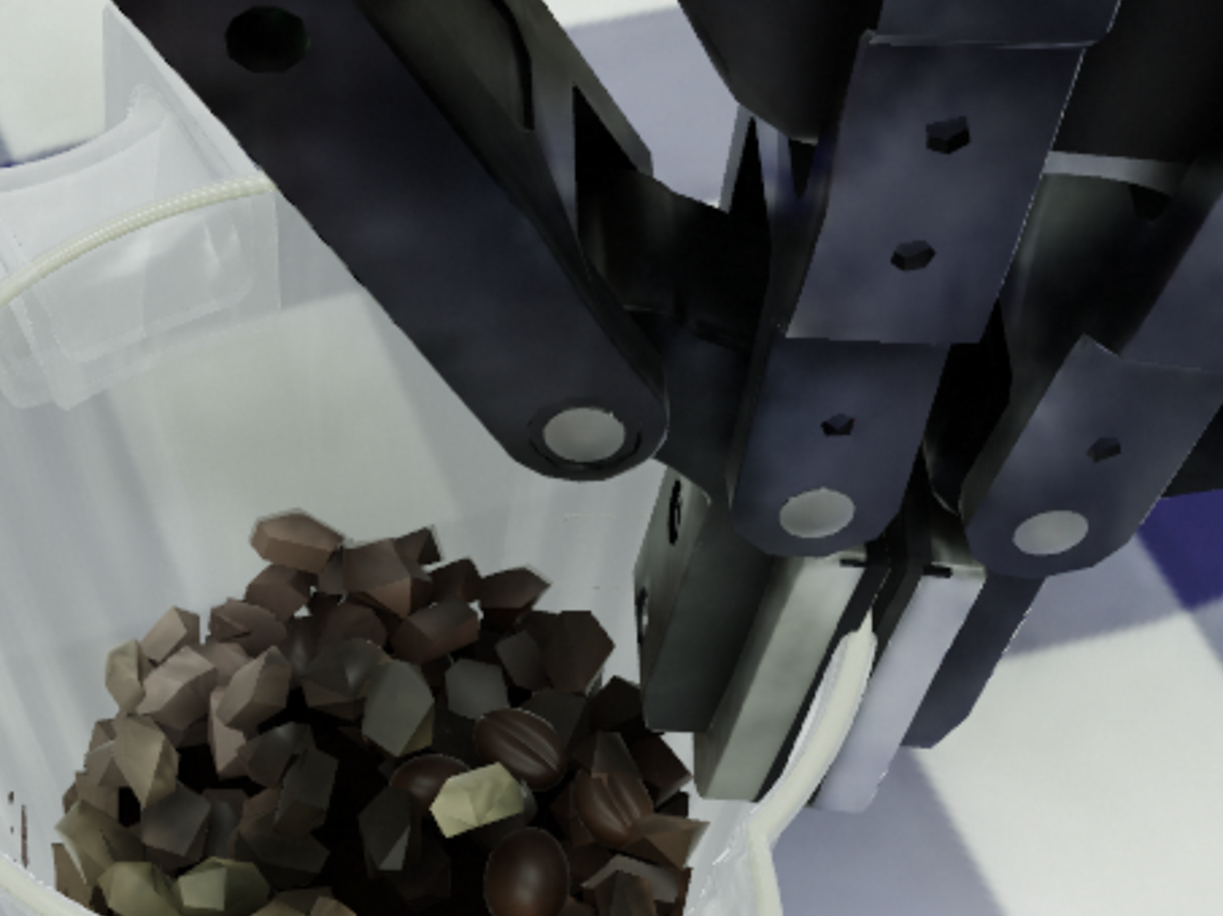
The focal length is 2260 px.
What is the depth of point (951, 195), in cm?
13.0
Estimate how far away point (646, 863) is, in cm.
22.4
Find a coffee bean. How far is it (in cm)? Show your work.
Position in the image: (514, 741)
Edge pixels: (478, 721), (566, 771)
Span in the image = sqrt((566 - 478)^2 + (771 - 721)^2) = 101 px
True span ≈ 1.0 cm
Distance = focal length * true span / span in the image = 2260 * 1.0 / 101 = 22.4 cm
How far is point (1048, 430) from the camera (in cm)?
15.3
